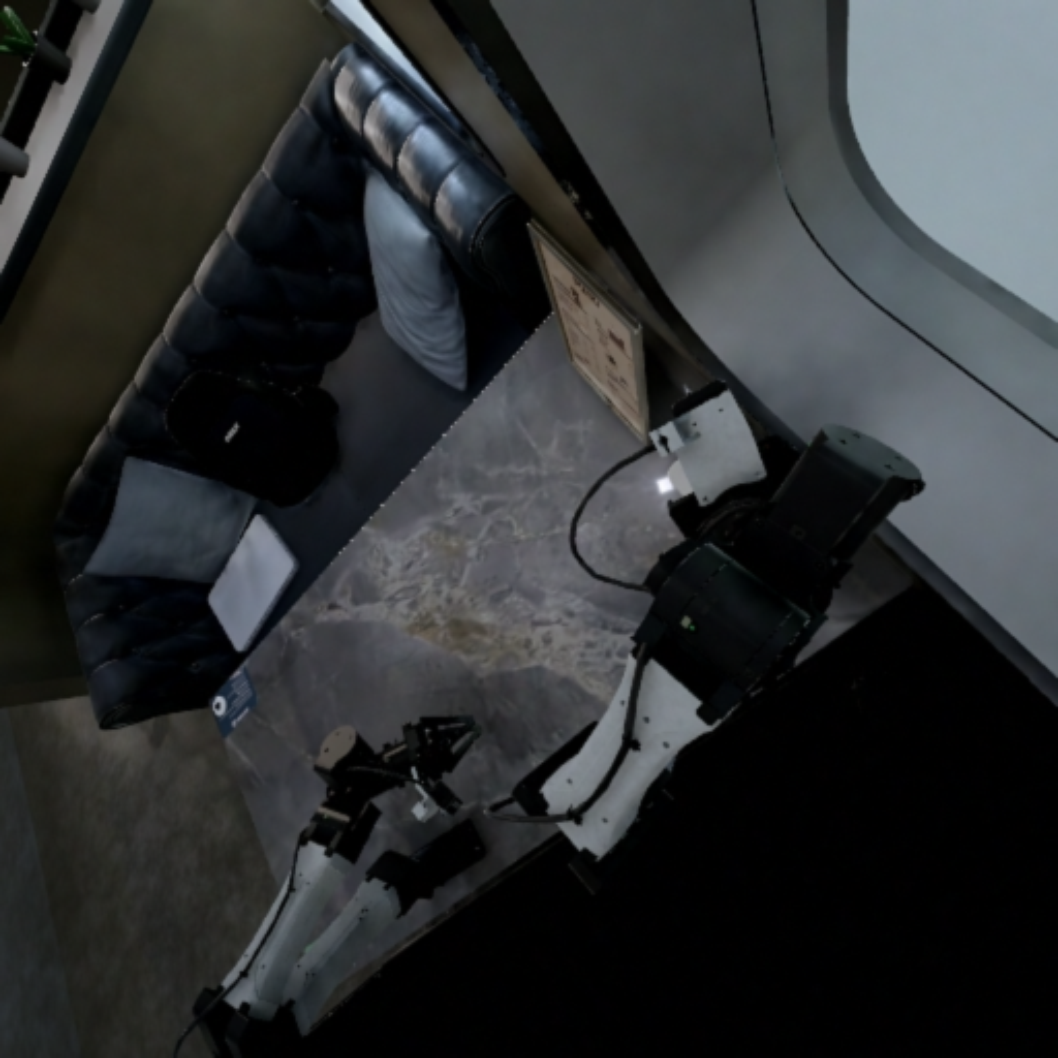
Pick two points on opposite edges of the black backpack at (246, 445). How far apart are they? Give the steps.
Actual span ≈ 33.8 cm
Edge pixels: (229, 485), (272, 384)
Span in pixels = sqrt((272 - 229)^2 + (485 - 384)^2) = 110 px
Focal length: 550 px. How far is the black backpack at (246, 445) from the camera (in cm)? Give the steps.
Distance = focal length * actual span / span in pixels = 550 * 33.8 / 110 = 169.0 cm
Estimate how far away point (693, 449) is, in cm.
40.0
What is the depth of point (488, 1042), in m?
1.260
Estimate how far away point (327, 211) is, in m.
1.411
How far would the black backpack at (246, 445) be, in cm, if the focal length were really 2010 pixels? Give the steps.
Distance = focal length * actual span / span in pixels = 2010 * 33.8 / 110 = 617.6 cm
